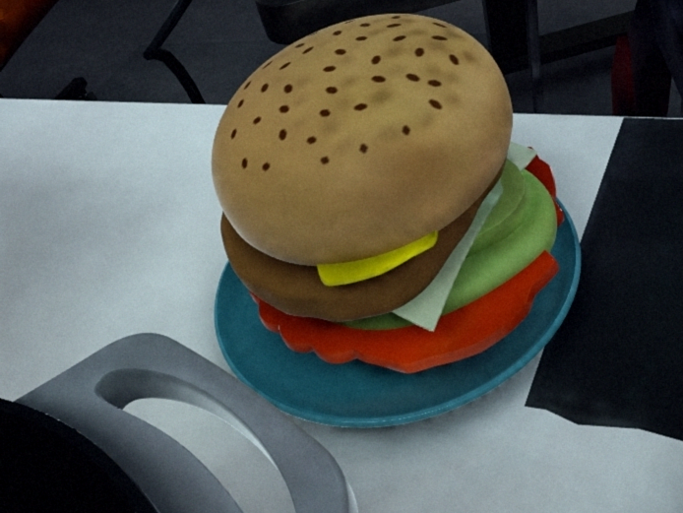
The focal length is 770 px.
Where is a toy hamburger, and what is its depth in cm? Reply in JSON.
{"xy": [330, 212], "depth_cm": 14.0}
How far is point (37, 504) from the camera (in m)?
0.11
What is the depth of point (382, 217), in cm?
14.0
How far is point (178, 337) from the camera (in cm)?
21.1
